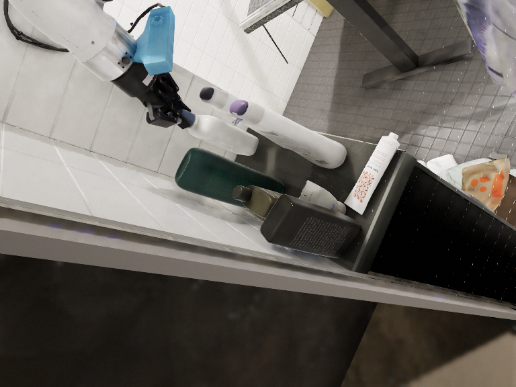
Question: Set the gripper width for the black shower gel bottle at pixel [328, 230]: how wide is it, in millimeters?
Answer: 73

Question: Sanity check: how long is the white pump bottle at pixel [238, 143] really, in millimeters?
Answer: 143

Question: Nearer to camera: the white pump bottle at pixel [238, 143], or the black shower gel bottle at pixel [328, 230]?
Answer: black shower gel bottle

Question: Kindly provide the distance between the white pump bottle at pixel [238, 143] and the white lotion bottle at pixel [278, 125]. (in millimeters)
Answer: 245

